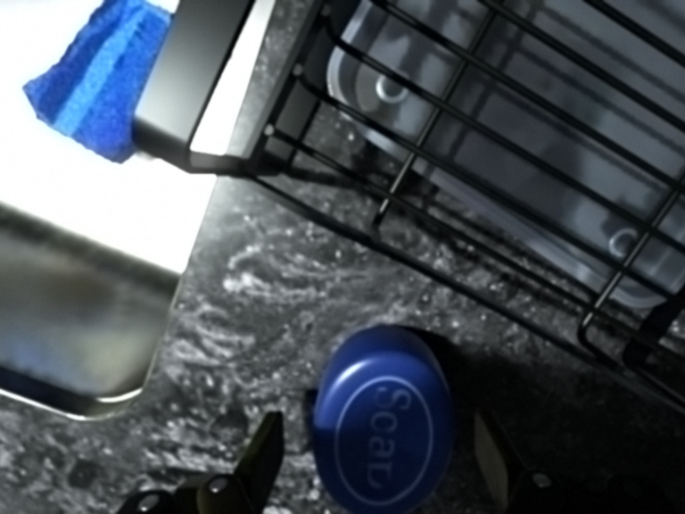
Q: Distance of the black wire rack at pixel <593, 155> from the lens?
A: 0.144 m
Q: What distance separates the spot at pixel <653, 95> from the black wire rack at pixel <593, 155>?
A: 0.030 m
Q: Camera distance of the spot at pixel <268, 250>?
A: 0.163 m
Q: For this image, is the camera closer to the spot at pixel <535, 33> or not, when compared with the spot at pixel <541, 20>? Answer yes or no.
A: yes
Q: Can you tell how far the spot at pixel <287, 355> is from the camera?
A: 0.172 m
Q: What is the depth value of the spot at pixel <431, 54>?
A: 0.141 m
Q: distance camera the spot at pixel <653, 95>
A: 0.139 m
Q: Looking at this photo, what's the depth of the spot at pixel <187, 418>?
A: 0.181 m
